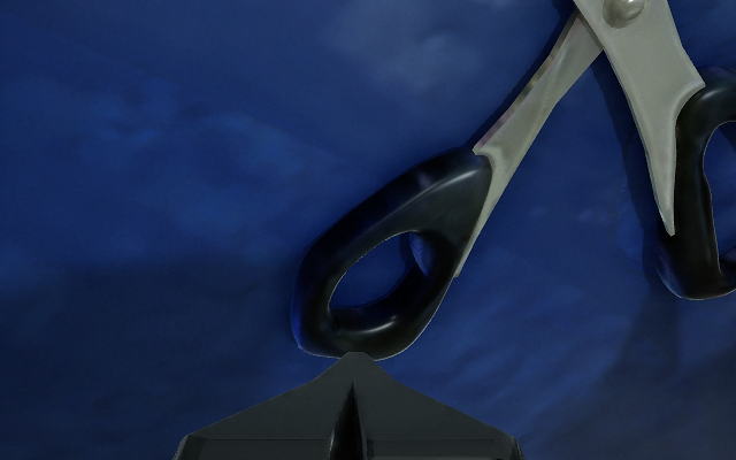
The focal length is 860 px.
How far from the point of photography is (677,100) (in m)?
0.207

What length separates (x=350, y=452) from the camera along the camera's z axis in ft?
0.545

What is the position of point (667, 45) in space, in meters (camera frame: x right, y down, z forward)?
(0.068, -0.042, 0.195)

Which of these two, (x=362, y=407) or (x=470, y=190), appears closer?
(x=362, y=407)

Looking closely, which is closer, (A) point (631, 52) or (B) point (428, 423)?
(B) point (428, 423)

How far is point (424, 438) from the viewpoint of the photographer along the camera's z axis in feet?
0.351

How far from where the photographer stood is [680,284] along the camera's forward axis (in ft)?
0.848

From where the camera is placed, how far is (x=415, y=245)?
215 mm

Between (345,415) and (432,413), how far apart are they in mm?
15

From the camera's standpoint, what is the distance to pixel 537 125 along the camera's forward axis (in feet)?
0.663

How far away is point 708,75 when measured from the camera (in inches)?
8.23

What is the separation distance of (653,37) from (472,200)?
0.055 metres

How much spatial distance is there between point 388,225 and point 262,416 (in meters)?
0.090

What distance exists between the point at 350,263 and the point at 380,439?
10.2cm

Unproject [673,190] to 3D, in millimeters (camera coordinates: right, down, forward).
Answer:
(81, -11, 228)

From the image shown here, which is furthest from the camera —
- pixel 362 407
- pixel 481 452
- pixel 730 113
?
pixel 730 113

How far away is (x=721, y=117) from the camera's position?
0.699ft

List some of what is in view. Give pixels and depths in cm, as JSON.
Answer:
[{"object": "black handled scissors", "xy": [687, 115], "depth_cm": 20.9}]
